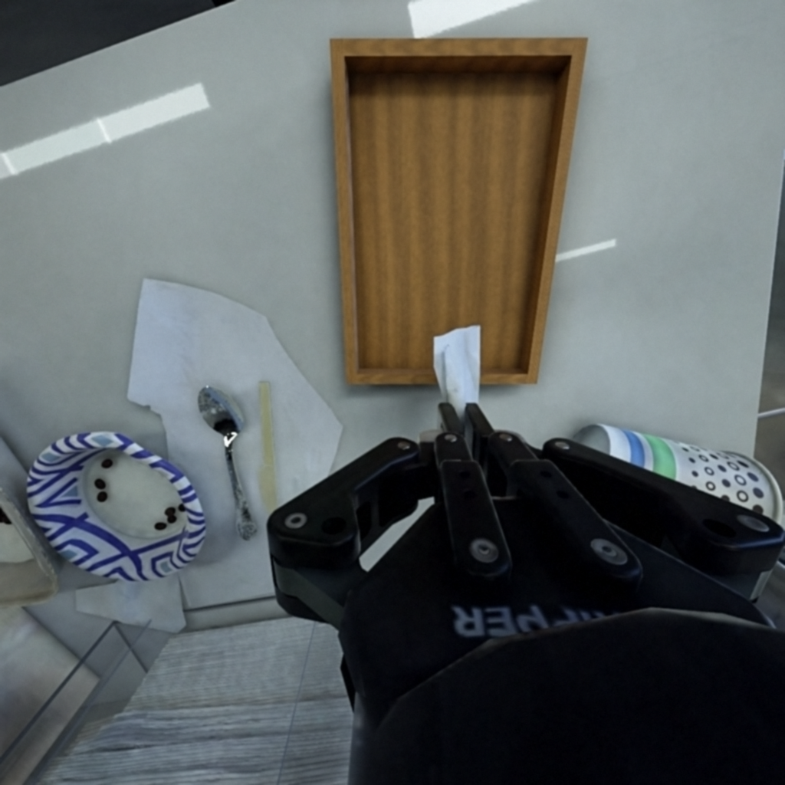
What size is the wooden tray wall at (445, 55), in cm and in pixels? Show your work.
Actual size ≈ 13.4 cm
Opposite edges: (344, 55), (571, 55)
Size in pixels = 571 - 344 = 227 px
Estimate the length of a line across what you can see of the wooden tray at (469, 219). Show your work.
Actual size ≈ 13.4 cm
Opposite edges: (353, 221), (538, 220)
Size in pixels = √((538 - 353)² + (221 - 220)²) = 185 px
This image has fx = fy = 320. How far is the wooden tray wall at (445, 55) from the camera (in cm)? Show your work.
Depth = focal length · actual size / size in pixels = 320 · 13.4 / 227 = 18.9 cm
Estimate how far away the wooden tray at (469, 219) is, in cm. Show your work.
Depth = focal length · actual size / size in pixels = 320 · 13.4 / 185 = 23.2 cm
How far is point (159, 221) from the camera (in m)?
0.241
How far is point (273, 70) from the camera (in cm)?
21.2
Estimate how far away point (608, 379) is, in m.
0.278
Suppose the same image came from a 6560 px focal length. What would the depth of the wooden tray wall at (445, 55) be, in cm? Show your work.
Depth = focal length · actual size / size in pixels = 6560 · 13.4 / 227 = 387.2 cm
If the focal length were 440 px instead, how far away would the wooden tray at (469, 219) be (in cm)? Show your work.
Depth = focal length · actual size / size in pixels = 440 · 13.4 / 185 = 31.9 cm
